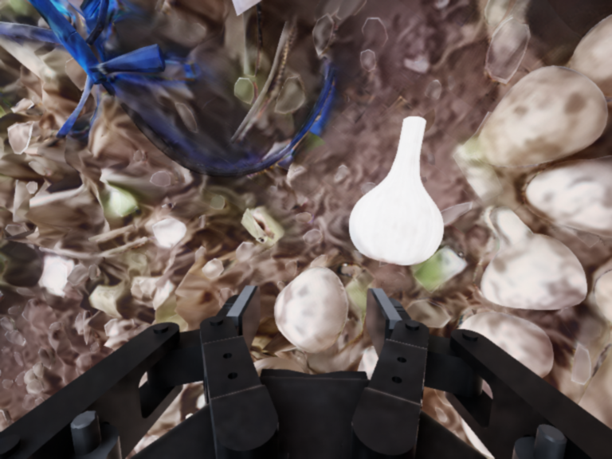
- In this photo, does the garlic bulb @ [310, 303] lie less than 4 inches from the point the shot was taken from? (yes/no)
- no
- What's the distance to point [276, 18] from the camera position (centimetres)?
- Its depth is about 16.3 centimetres.
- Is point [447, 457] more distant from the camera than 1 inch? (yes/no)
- yes
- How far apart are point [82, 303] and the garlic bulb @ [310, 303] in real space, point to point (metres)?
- Roughly 0.158 metres in a straight line.
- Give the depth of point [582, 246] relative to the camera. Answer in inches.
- Depth: 5.7 inches.
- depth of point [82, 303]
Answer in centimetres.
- Roughly 19.2 centimetres from the viewpoint.
